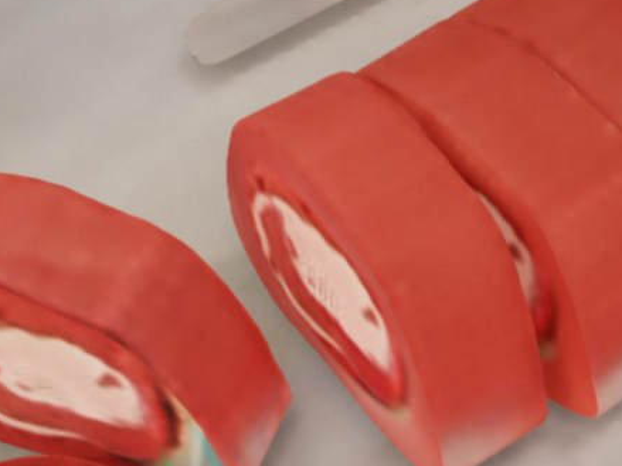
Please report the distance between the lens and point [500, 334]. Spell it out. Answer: Two hundred sixty-eight millimetres
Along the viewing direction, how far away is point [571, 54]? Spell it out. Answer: Two hundred eighty-six millimetres
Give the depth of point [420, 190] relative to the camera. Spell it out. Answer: Two hundred sixty-six millimetres
